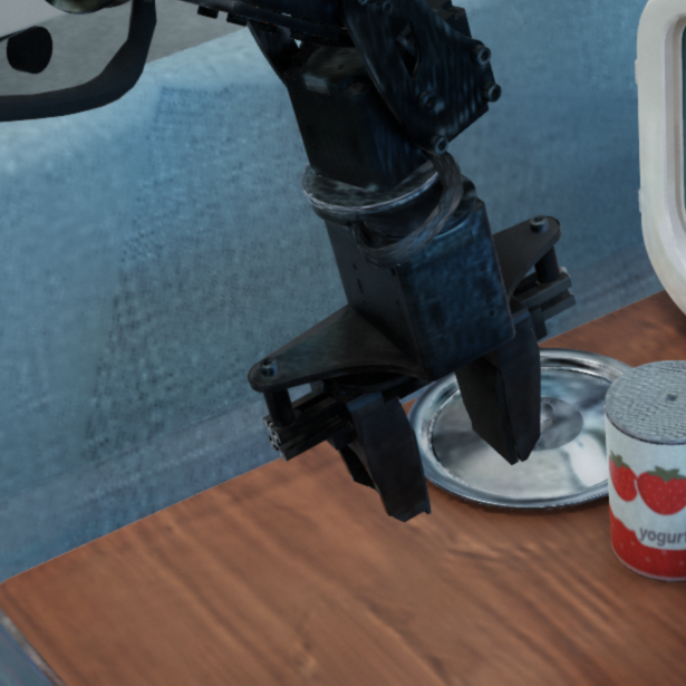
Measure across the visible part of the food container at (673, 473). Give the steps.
True size ≈ 7.5 cm
Opposite edges: (673, 360), (673, 582)
Apparent size = 582 - 360 = 222 px
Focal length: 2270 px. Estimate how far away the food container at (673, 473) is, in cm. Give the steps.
Distance from the camera = focal length * true size / apparent size = 2270 * 7.5 / 222 = 76.7 cm
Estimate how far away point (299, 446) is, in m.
0.638
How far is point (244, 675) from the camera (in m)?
0.745
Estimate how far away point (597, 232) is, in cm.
104.3
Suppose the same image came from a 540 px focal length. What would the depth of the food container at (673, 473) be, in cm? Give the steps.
Distance from the camera = focal length * true size / apparent size = 540 * 7.5 / 222 = 18.2 cm
